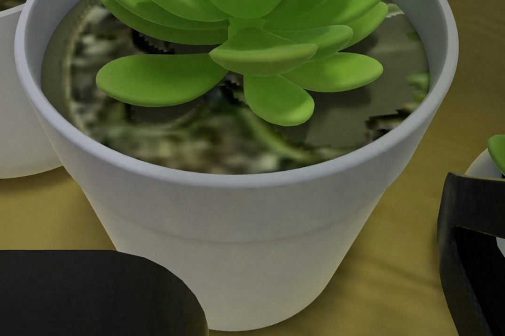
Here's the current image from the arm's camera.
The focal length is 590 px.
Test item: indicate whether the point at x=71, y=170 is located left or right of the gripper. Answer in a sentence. To center on the point at x=71, y=170, the arm must translate left.
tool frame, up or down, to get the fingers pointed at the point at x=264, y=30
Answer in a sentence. In gripper coordinates, pointing straight at the point at x=264, y=30 requires the gripper to move up.
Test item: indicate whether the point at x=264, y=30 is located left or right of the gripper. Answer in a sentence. To center on the point at x=264, y=30, the arm must translate right.
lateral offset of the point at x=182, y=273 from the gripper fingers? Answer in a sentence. Measured sideways from the fingers, the position of the point at x=182, y=273 is 0.4 cm left.
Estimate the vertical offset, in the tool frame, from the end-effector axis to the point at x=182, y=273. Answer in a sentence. The up/down move of the end effector in its own frame that lines it up with the point at x=182, y=273 is 2.5 cm down.
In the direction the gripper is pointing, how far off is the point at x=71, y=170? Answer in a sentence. Along where the gripper points, the separation between its tips and the point at x=71, y=170 is 0.9 cm.
